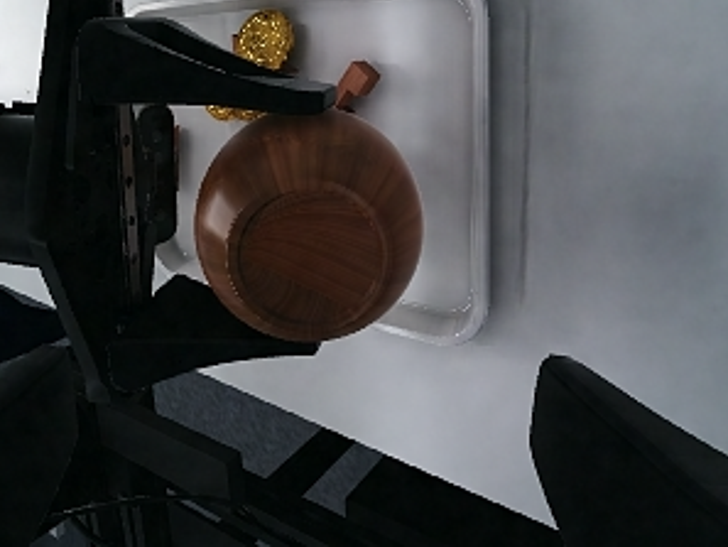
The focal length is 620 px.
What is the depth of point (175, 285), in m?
0.250
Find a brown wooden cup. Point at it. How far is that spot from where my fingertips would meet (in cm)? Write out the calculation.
Where the fingertips would meet: pixel (306, 395), depth ≈ 11.9 cm
Brown wooden cup: pixel (302, 190), depth ≈ 17.1 cm
Forward = object depth − fingertip depth = 17.1 − 11.9 = 5.2 cm
Right of the fingertips ≈ -0.2 cm
Down from the fingertips ≈ -4.0 cm
Straight-line distance = √(forward² + right² + down²) = √(5.2² + (-0.2)² + (-4.0)²) = 6.6 cm
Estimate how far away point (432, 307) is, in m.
0.311
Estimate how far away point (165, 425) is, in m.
0.456
